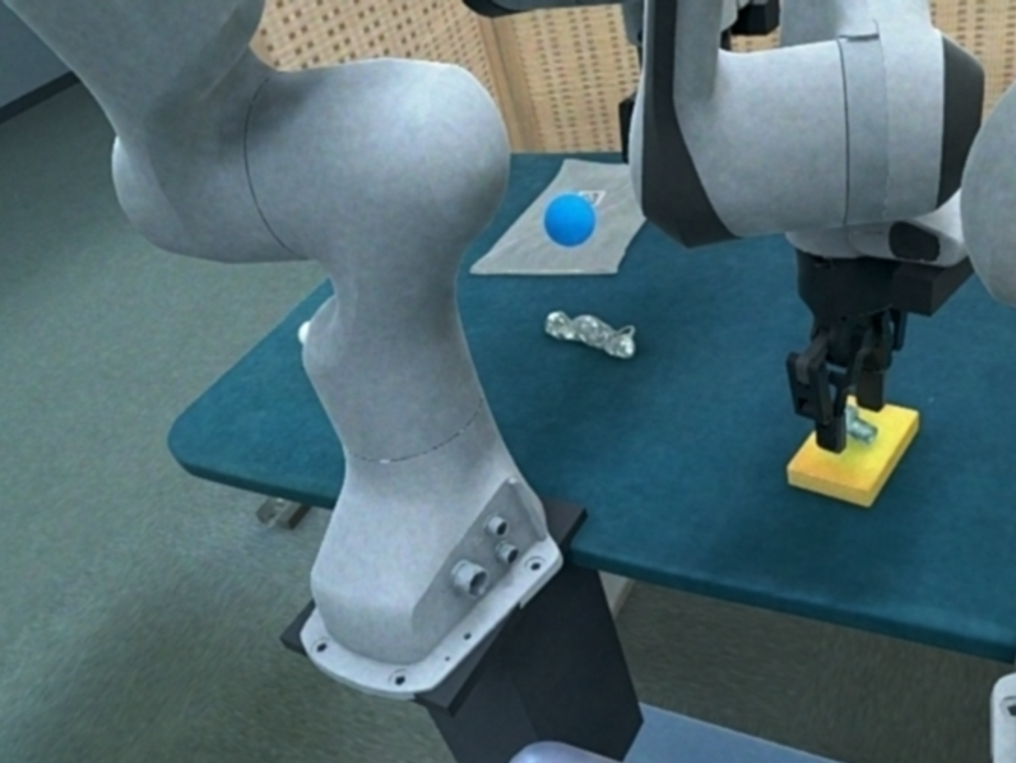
how wide would u say the blue ball is
[centimeters] A rough figure will do. Number only. 6
What distance separates the blue ball from the camera, in centimeters? A rough figure will do. Number only. 107
